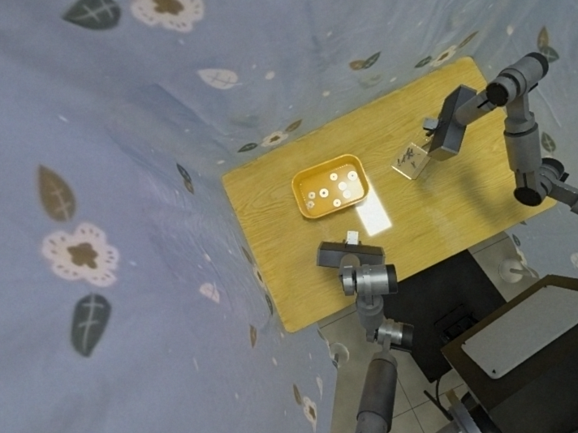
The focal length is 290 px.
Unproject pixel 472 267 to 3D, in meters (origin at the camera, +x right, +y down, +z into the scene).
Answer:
(0.879, 0.236, 1.184)

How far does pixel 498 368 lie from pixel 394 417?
145.0 cm

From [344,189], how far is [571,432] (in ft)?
2.516

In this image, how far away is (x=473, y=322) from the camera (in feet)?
3.499

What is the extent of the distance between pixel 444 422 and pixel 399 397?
26.5 cm

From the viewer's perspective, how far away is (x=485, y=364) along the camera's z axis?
0.418 meters

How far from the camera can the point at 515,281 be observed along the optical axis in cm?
138.4

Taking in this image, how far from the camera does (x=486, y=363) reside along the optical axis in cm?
41.9

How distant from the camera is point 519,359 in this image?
0.375 meters

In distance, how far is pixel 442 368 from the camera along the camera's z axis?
1185 millimetres

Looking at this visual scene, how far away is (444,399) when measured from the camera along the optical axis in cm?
144.7

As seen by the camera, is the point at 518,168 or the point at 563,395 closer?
the point at 563,395

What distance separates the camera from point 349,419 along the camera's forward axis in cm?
157.4

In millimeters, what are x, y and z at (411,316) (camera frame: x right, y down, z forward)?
(598, 464, 1240)

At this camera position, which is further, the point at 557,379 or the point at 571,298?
the point at 571,298

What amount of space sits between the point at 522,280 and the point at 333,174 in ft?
4.381

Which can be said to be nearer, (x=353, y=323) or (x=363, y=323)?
(x=363, y=323)
